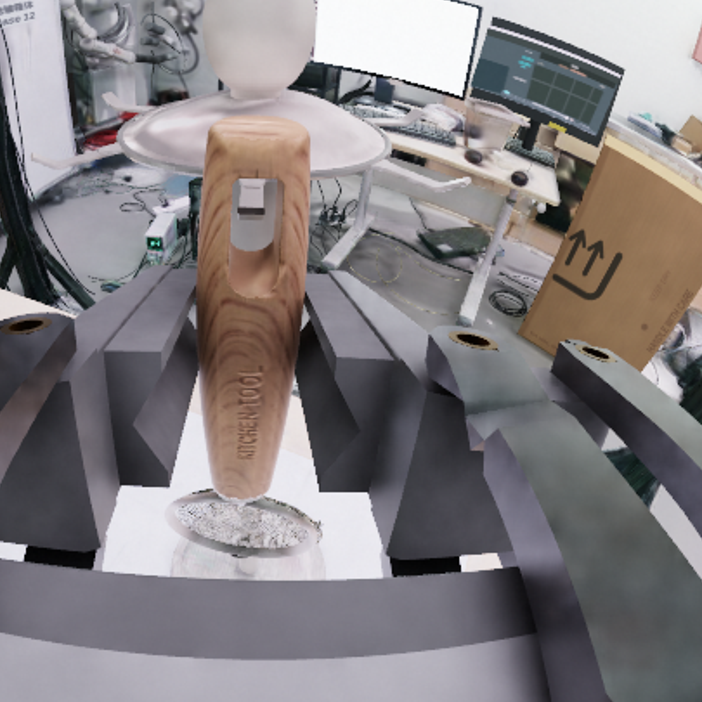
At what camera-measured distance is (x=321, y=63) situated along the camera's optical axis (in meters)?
1.58

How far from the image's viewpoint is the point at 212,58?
0.11m

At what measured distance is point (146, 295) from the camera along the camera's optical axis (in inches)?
2.98

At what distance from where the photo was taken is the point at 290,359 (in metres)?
0.10

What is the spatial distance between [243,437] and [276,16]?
0.359ft

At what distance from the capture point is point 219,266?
0.08 m

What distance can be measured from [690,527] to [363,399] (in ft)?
6.17

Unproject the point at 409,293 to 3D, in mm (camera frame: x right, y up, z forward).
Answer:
(241, 231, 1865)

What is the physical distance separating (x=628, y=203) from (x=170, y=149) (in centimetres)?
161.2

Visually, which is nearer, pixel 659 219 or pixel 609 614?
pixel 609 614

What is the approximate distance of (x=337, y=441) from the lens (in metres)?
0.07

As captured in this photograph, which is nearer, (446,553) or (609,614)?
(609,614)

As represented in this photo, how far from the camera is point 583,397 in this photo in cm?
5.1

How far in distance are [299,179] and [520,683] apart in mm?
69

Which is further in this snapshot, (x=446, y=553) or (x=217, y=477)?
(x=217, y=477)

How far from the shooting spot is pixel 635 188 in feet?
4.17

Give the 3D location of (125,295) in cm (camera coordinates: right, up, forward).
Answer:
(-3.9, 1.0, 7.3)
